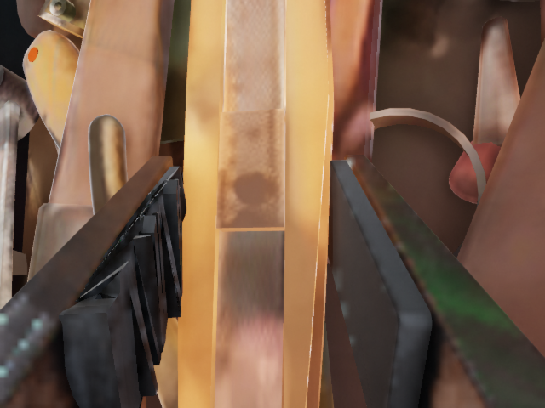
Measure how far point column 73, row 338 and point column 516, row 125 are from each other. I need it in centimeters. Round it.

9 cm.

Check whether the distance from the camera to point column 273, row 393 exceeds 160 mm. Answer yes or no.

No.

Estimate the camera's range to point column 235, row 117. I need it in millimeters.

80 mm.

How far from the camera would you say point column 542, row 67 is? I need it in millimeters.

90 mm.

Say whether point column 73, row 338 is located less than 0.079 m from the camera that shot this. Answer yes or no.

Yes.

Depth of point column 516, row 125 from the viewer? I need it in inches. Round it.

4 in.

